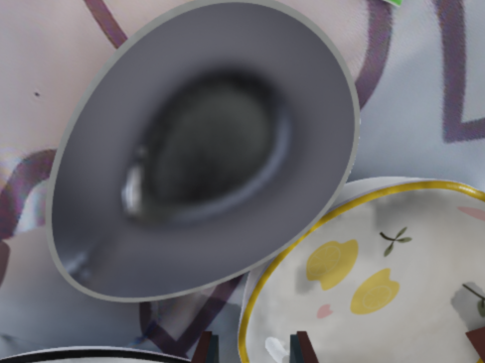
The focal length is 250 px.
Tell me the width of the grey oval bowl at (139, 169) in the real world. [cm] Use a full sentence. In reality, the grey oval bowl at (139, 169) is 11.7 centimeters wide.
From this vantage point, how far off is the grey oval bowl at (139, 169) (cm)? Use a full sentence. Measured from the camera, the grey oval bowl at (139, 169) is 12.0 centimeters away.
